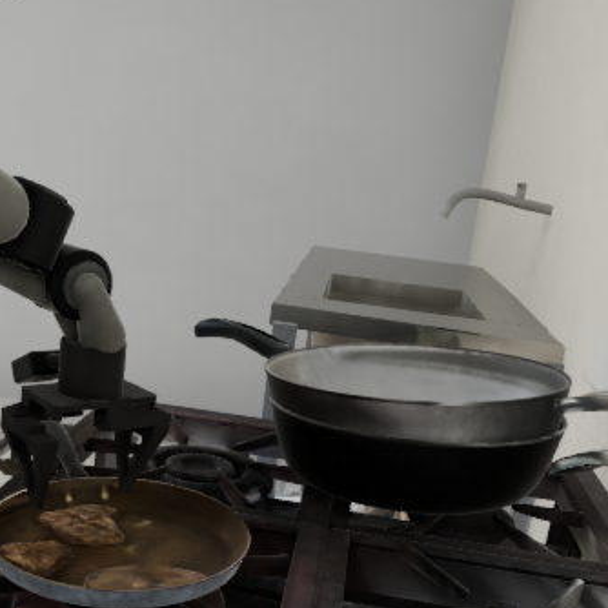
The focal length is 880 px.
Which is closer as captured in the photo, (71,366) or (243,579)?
(71,366)

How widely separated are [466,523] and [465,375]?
213mm

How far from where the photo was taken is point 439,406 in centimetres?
80.3

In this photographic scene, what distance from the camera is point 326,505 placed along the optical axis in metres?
0.91

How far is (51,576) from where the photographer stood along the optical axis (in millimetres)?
678

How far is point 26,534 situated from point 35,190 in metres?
0.30

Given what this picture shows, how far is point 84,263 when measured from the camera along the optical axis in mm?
700

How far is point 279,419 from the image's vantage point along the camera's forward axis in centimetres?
91.5

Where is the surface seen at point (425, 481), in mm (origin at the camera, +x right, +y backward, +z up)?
(113, -824, -167)

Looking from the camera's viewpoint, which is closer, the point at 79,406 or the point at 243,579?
the point at 79,406

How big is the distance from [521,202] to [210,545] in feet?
4.40

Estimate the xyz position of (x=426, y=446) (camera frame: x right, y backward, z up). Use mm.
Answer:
(113, -810, -132)

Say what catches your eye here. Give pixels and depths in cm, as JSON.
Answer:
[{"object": "large black pan", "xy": [401, 477], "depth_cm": 82.5}]

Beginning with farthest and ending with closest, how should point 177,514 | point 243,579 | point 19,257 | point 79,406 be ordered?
point 243,579, point 177,514, point 79,406, point 19,257

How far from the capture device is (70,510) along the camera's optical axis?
0.78 metres

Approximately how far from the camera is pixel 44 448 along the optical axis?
699 millimetres

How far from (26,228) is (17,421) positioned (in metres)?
0.17

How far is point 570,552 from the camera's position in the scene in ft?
3.83
